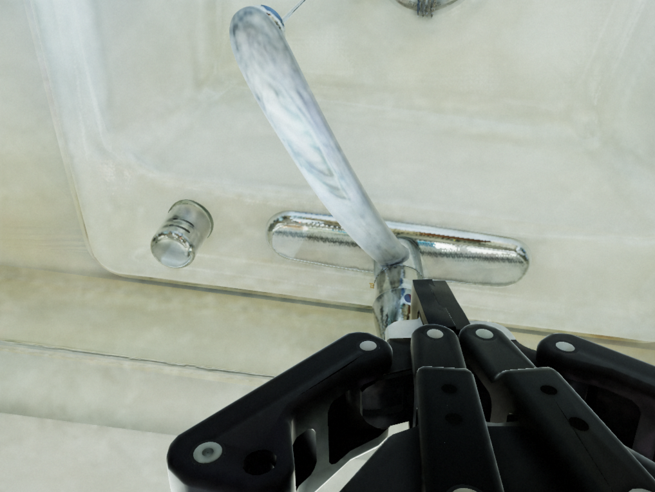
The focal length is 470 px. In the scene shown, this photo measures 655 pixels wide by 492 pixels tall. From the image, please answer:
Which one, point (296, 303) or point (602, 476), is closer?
point (602, 476)

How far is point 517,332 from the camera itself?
1.699ft

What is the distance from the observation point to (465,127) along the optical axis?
557 millimetres

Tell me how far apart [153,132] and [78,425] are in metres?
0.28

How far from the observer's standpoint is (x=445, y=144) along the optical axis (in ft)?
1.75

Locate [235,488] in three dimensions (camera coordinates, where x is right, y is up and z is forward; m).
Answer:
(-0.015, -0.039, 0.076)

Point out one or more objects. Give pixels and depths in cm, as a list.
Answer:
- shiny cylinder [185,227]: 41.4 cm
- faucet spout [351,204]: 29.4 cm

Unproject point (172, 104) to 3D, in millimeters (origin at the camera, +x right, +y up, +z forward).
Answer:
(-166, 151, 498)

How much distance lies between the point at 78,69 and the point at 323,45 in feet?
0.88

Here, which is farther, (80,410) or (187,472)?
(80,410)

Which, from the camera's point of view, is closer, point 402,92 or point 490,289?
point 490,289

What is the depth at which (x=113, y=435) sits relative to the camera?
1.271ft

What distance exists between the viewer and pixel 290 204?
0.44 m

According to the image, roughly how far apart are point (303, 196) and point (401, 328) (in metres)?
0.32

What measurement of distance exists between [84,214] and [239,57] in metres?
0.31

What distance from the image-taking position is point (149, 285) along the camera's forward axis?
20.60 inches

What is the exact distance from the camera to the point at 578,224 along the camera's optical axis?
0.44 meters

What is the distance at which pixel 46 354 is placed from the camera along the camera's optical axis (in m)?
0.47
